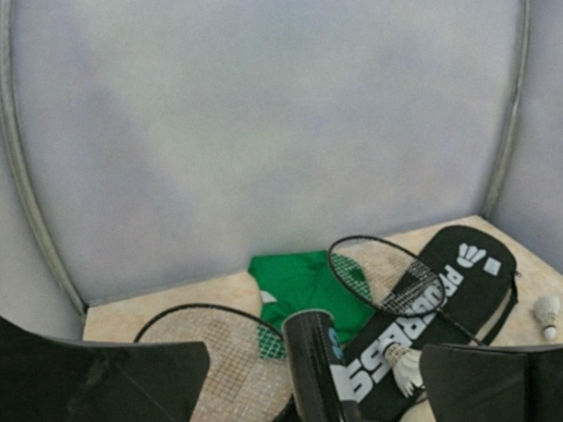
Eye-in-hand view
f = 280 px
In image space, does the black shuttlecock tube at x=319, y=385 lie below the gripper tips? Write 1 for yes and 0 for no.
1.
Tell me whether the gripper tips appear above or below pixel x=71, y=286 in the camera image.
The gripper tips appear below pixel x=71, y=286 in the camera image.
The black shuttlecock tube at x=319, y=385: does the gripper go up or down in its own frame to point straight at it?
It's down in the gripper's frame.
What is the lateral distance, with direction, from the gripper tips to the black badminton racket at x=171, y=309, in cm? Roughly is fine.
Just about 22 centimetres left.
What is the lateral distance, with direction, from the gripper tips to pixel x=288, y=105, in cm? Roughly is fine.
Just about 5 centimetres left.
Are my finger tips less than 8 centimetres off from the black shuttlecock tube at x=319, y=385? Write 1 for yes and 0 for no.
0
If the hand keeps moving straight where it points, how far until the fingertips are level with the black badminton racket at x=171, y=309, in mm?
232 millimetres ahead.
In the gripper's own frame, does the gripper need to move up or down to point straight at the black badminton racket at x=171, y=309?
Shift down.
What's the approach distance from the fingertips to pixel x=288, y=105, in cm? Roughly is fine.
Estimated 44 centimetres.
